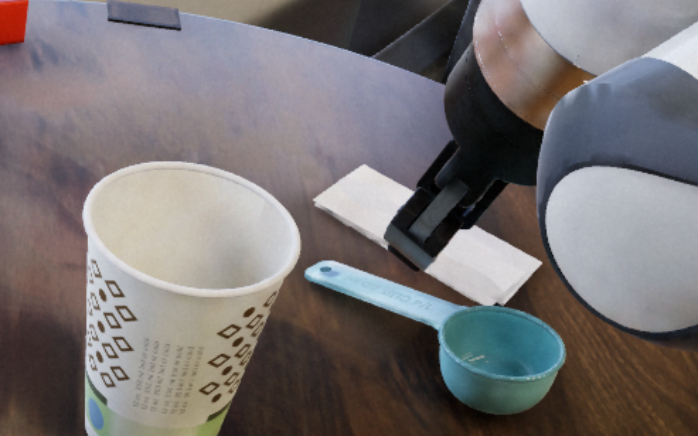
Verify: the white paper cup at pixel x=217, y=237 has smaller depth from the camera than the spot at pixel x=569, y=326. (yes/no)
yes
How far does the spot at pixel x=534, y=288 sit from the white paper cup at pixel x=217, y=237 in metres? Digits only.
0.240
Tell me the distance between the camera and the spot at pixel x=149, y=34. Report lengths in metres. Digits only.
0.919
